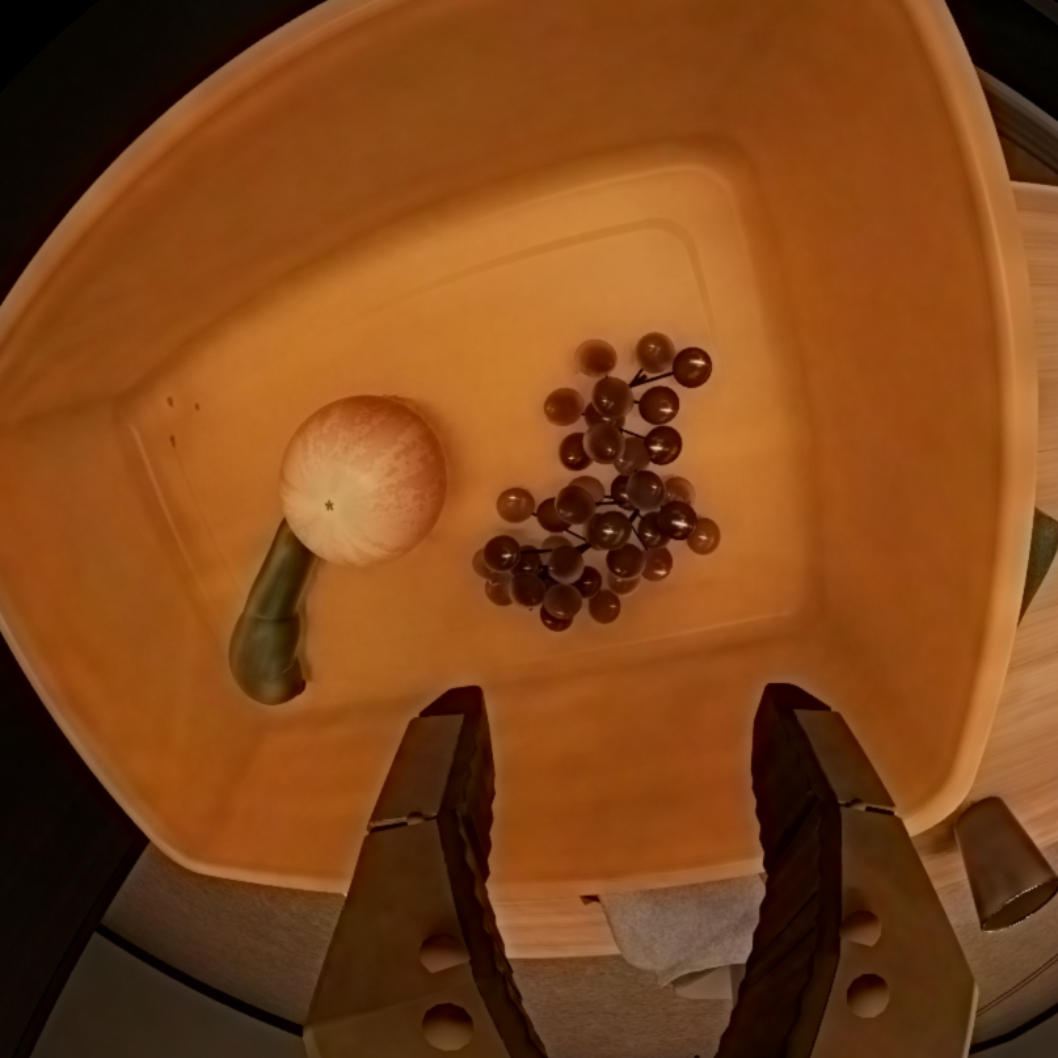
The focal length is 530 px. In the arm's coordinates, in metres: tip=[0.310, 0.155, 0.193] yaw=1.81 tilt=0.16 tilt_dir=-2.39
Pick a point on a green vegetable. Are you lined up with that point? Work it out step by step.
Green vegetable: pixel (266, 646)
Going straight down, the gripper lands at: (624, 536)
Offset right in the image ~ -0.187 m
Offset up in the image ~ -0.062 m
Image right, in the arm's axes = (cos(yaw), sin(yaw)) = (cos(1.81), sin(1.81)) = (-0.237, 0.972)
Image up, in the arm's axes = (-sin(yaw), cos(yaw)) = (-0.972, -0.237)
Move = offset right * image right + offset up * image up = -0.187 * (-0.237, 0.972) + (-0.062) * (-0.972, -0.237) = (0.105, -0.167) m
Goal = tip + move = (0.310, 0.155) + (0.105, -0.167) = (0.415, -0.012) m
Distance to move = sqrt(0.105**2 + (-0.167)**2) = 0.197 m
Lined up (within 0.02 m)? 0.197 >= 0.02, so no
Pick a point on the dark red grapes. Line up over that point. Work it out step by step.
Dark red grapes: pixel (557, 590)
Going straight down, the gripper lands at: (624, 536)
Offset right in the image ~ -0.028 m
Offset up in the image ~ -0.028 m
Image right, in the arm's axes = (cos(yaw), sin(yaw)) = (cos(1.81), sin(1.81)) = (-0.237, 0.972)
Image up, in the arm's axes = (-sin(yaw), cos(yaw)) = (-0.972, -0.237)
Move = offset right * image right + offset up * image up = -0.028 * (-0.237, 0.972) + (-0.028) * (-0.972, -0.237) = (0.034, -0.021) m
Goal = tip + move = (0.310, 0.155) + (0.034, -0.021) = (0.344, 0.134) m
Distance to move = sqrt(0.034**2 + (-0.021)**2) = 0.040 m
Lined up already (within 0.02 m)? 0.040 >= 0.02, so no
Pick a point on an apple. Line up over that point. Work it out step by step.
Apple: pixel (375, 487)
Going straight down, the gripper lands at: (624, 536)
Offset right in the image ~ -0.089 m
Offset up in the image ~ 0.032 m
Image right, in the arm's axes = (cos(yaw), sin(yaw)) = (cos(1.81), sin(1.81)) = (-0.237, 0.972)
Image up, in the arm's axes = (-sin(yaw), cos(yaw)) = (-0.972, -0.237)
Move = offset right * image right + offset up * image up = -0.089 * (-0.237, 0.972) + 0.032 * (-0.972, -0.237) = (-0.010, -0.094) m
Goal = tip + move = (0.310, 0.155) + (-0.010, -0.094) = (0.300, 0.061) m
Distance to move = sqrt((-0.010)**2 + (-0.094)**2) = 0.095 m
Lined up already (within 0.02 m)? 0.095 >= 0.02, so no
